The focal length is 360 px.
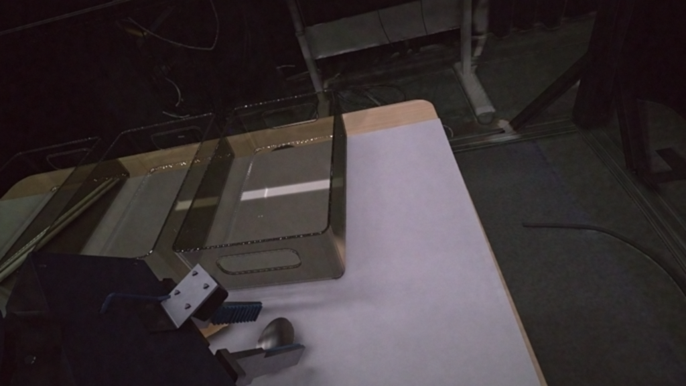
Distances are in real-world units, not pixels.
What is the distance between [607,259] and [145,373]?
1.11 metres

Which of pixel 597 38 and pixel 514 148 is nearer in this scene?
pixel 597 38

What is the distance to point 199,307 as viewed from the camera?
0.23 metres

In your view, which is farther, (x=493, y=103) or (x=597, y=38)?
(x=493, y=103)

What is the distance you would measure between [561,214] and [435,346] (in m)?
0.97

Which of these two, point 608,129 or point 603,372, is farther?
point 608,129

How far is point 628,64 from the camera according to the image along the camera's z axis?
107.8 centimetres

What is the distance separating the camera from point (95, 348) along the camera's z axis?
7.08 inches

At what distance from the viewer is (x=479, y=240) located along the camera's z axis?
1.183 feet

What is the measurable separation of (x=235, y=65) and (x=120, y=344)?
6.328 feet

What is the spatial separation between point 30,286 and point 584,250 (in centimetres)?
114.7

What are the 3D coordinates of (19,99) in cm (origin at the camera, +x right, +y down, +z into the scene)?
(-111.2, -32.1, 122.7)

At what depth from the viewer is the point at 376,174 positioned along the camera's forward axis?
0.47m

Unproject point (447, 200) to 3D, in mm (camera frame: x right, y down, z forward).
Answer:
(119, 8, 408)

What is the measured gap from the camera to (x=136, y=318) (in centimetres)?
21.5

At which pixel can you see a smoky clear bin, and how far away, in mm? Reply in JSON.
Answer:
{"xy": [244, 231], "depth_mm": 439}

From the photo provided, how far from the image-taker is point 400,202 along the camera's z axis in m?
0.42

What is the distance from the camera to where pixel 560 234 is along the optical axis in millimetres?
1029
